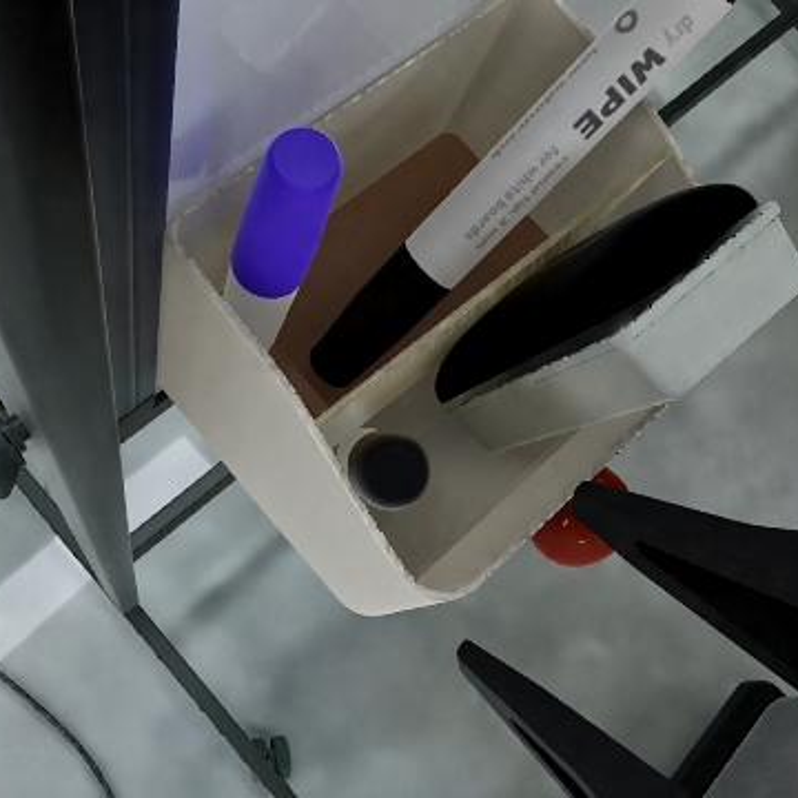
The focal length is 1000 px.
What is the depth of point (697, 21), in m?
0.221
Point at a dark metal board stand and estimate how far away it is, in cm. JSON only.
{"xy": [5, 123], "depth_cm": 11.1}
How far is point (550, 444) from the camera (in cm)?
32.7
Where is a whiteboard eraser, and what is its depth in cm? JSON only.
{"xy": [666, 307], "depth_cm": 21.5}
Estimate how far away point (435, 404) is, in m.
0.324
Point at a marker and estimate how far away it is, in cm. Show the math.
Position in the image: (384, 484)
Edges: (383, 430), (383, 509)
Apparent size = 509 − 430 = 79 px
True size ≈ 1.7 cm
Depth = focal length × true size ÷ apparent size = 1000 × 1.7 ÷ 79 = 21.5 cm
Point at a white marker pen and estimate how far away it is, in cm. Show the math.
Position in the image: (621, 80)
Edges: (489, 151), (540, 201)
Apparent size = √((540 − 489)² + (201 − 151)²) = 71 px
True size ≈ 1.7 cm
Depth = focal length × true size ÷ apparent size = 1000 × 1.7 ÷ 71 = 23.9 cm
